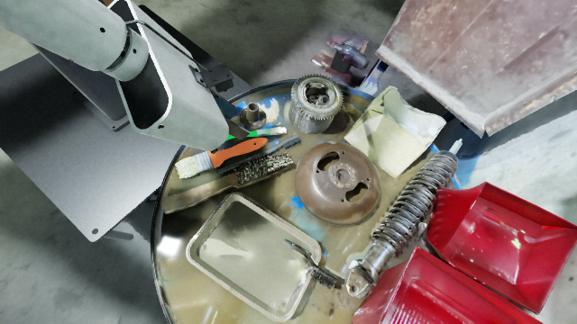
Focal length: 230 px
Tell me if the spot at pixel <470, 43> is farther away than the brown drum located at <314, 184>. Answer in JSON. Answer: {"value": true}
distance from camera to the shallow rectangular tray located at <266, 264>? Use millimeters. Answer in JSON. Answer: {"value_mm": 346}
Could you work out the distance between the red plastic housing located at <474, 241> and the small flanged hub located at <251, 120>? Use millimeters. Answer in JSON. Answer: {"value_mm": 424}
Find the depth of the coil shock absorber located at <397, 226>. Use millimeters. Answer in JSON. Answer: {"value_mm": 375}
